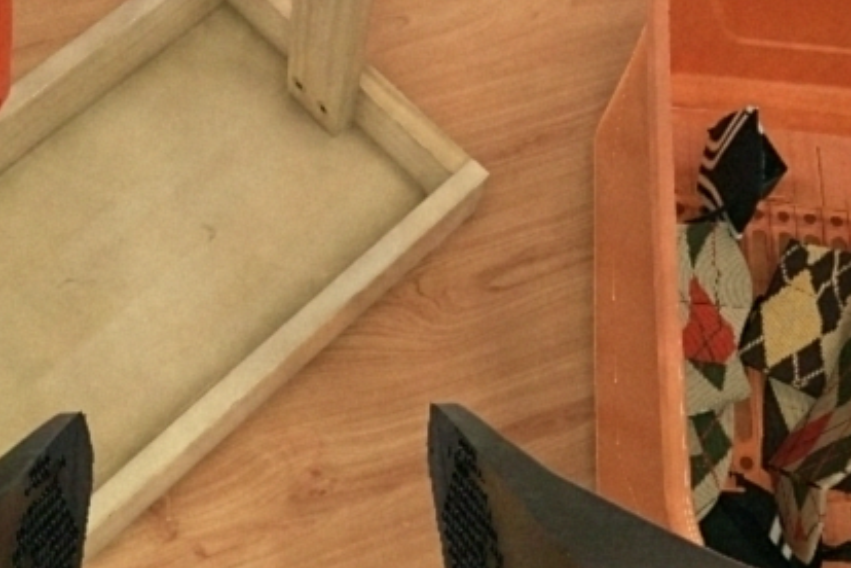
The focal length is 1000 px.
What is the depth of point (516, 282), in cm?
62.5
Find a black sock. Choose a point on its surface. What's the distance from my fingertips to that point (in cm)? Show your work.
Where the fingertips would meet: pixel (253, 404), depth ≈ 14.0 cm
Black sock: pixel (734, 196), depth ≈ 58.3 cm
Forward = object depth − fingertip depth = 58.3 − 14.0 = 44.3 cm
Right of the fingertips ≈ 25.4 cm
Down from the fingertips ≈ -6.4 cm
Straight-line distance = √(forward² + right² + down²) = √(44.3² + 25.4² + (-6.4)²) = 51.5 cm
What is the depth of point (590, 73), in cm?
68.1
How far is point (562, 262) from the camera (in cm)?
63.1
